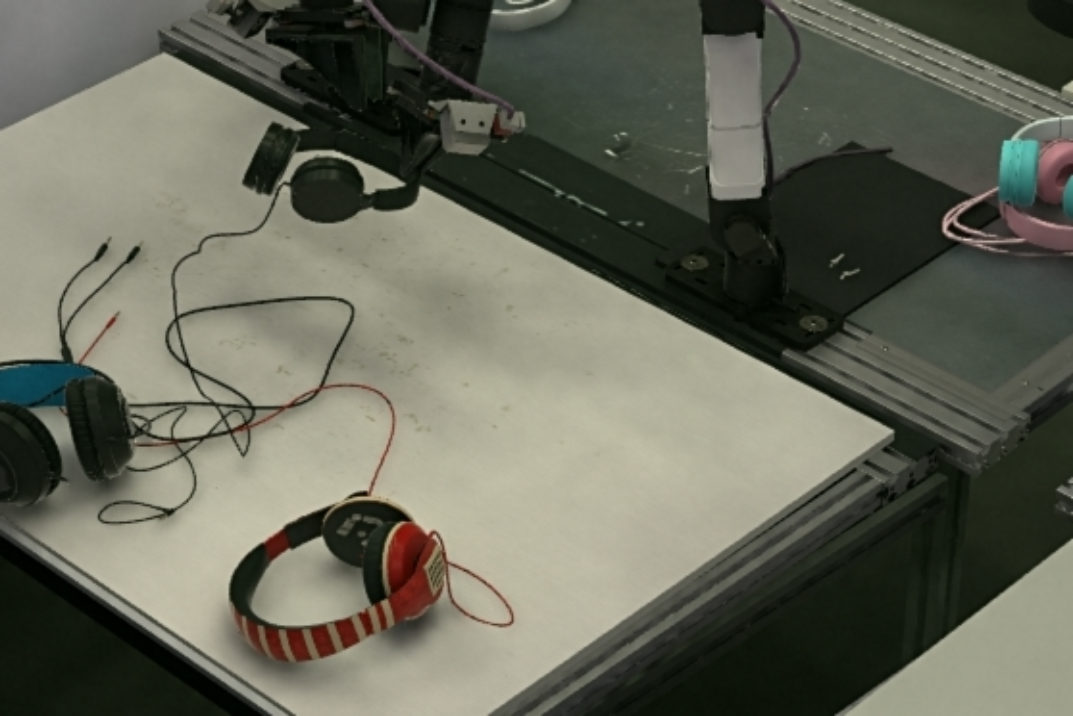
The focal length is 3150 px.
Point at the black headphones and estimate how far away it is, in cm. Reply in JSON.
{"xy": [339, 201], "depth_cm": 311.2}
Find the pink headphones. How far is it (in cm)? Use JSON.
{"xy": [1016, 222], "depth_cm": 338.5}
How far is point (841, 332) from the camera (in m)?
3.30
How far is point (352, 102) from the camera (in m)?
3.22
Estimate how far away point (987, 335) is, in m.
3.27
